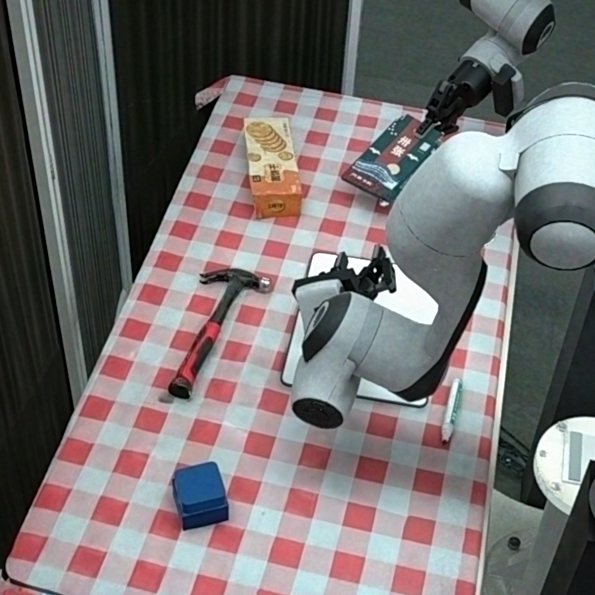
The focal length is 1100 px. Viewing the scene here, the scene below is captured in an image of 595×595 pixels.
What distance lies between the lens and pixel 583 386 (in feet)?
6.596

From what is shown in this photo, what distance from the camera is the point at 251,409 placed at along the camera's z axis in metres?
1.632

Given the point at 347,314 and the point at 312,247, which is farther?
the point at 312,247

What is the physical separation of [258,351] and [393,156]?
18.07 inches

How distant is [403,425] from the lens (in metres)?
1.619

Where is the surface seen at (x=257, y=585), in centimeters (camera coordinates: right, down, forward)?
(-5.1, 37.1, 142.7)

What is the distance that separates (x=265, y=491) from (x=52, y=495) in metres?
0.290

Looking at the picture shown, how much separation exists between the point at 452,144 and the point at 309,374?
40.1 centimetres

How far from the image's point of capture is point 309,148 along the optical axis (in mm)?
2080

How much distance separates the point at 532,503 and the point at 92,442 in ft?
3.523

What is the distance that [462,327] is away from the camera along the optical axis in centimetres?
130.4

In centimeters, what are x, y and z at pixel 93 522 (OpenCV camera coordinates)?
(-27.2, 30.0, 148.5)

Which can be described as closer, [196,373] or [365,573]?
[365,573]

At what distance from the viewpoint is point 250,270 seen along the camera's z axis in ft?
6.048

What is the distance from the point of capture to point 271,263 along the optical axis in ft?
6.091

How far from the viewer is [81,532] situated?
1.473m

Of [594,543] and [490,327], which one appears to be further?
[490,327]
